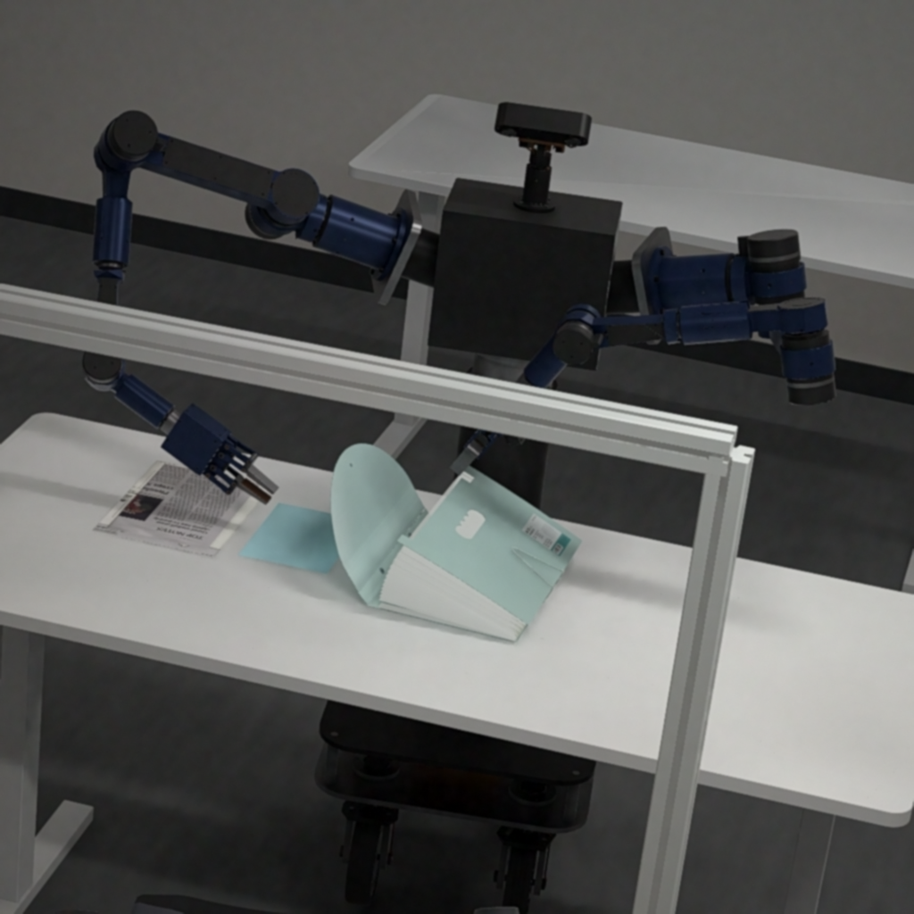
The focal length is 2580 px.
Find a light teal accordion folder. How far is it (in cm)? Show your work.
Location: (443, 562)
Edge pixels: (331, 514), (563, 572)
Span in the image = sqrt((563 - 331)**2 + (572 - 514)**2) = 239 px
Real span ~ 39.0 cm
Depth = focal length * real span / span in the image = 2580 * 39.0 / 239 = 421.0 cm
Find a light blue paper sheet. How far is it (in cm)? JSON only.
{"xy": [275, 541], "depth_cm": 419.7}
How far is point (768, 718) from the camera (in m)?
3.845
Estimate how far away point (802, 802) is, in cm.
367.0
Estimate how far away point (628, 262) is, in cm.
432.0
